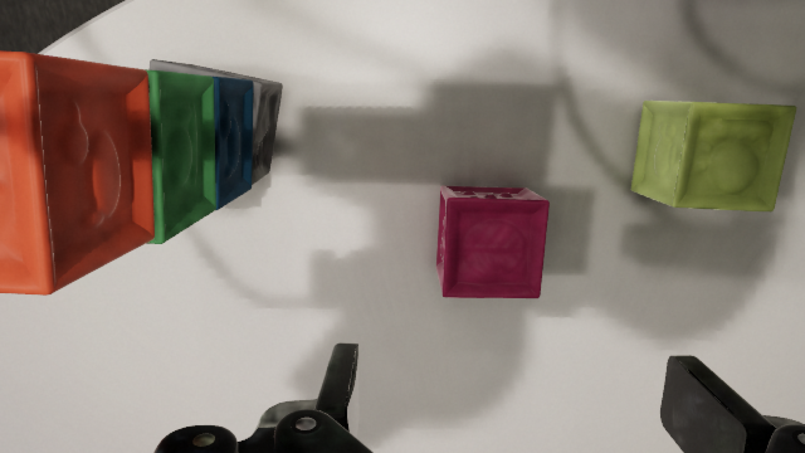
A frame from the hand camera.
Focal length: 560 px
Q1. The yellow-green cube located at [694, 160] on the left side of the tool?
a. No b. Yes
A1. a. No

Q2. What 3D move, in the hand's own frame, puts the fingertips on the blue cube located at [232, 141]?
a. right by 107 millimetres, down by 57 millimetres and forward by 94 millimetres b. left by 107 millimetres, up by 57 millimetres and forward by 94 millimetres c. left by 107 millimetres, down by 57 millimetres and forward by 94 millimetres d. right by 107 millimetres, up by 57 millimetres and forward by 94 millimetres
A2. b. left by 107 millimetres, up by 57 millimetres and forward by 94 millimetres

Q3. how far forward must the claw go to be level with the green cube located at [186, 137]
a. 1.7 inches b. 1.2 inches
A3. a. 1.7 inches

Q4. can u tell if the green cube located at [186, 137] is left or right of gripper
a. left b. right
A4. a. left

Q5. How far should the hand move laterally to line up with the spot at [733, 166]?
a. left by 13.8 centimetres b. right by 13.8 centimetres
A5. b. right by 13.8 centimetres

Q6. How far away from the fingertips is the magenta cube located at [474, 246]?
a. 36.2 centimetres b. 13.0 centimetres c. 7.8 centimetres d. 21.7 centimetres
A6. b. 13.0 centimetres

